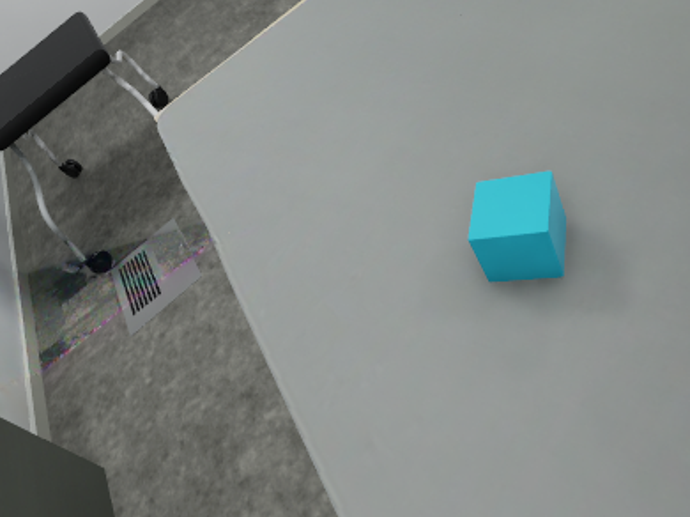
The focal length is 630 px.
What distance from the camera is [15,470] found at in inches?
46.75

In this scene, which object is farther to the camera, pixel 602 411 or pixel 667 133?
pixel 667 133

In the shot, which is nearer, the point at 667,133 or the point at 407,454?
the point at 407,454

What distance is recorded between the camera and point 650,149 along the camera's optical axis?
360 mm

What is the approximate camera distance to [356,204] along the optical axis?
44.3cm

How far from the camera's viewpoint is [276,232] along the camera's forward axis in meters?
0.46

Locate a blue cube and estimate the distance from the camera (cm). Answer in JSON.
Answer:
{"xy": [522, 241], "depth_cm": 31.8}

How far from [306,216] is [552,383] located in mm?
220

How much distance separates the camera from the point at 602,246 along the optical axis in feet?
1.10

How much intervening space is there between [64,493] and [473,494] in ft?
4.05

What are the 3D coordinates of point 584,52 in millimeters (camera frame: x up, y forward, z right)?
(136, 431, 158)

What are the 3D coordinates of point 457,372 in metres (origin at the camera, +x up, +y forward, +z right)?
(-0.060, 0.330, 0.058)

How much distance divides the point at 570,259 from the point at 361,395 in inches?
5.26

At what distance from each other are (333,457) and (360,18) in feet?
1.37

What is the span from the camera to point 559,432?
0.947ft

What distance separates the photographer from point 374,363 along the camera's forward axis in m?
0.36

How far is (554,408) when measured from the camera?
29.6 cm

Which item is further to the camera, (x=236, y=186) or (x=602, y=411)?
(x=236, y=186)
